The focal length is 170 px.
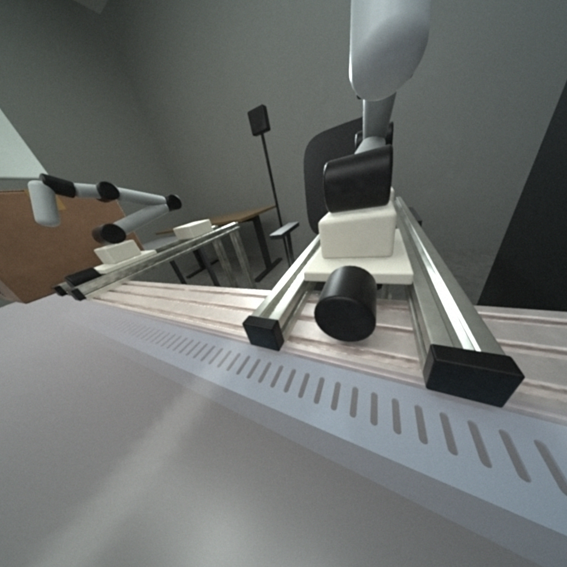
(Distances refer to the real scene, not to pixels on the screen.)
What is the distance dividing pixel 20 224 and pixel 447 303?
80.3 cm

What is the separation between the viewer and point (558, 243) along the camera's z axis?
1.551 feet

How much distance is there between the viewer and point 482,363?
8.3 centimetres

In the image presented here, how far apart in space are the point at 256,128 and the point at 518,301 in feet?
4.90

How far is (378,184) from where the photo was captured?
6.09 inches

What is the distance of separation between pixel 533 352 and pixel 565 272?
65.9 cm

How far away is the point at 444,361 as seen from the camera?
8.8 cm

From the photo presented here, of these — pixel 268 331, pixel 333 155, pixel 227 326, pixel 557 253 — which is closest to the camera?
pixel 268 331

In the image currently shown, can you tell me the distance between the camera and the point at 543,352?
0.12m

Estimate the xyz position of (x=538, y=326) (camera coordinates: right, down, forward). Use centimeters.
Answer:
(18.3, 3.1, 12.5)

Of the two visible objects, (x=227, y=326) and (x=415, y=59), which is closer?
(x=415, y=59)

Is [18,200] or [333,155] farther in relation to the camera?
[333,155]

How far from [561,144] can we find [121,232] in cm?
122.0

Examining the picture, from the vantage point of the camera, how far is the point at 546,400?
0.299 ft

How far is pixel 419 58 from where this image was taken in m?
0.08

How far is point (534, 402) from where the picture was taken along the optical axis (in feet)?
0.30

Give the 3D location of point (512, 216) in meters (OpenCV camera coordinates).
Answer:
(0.843, -0.247, 0.640)
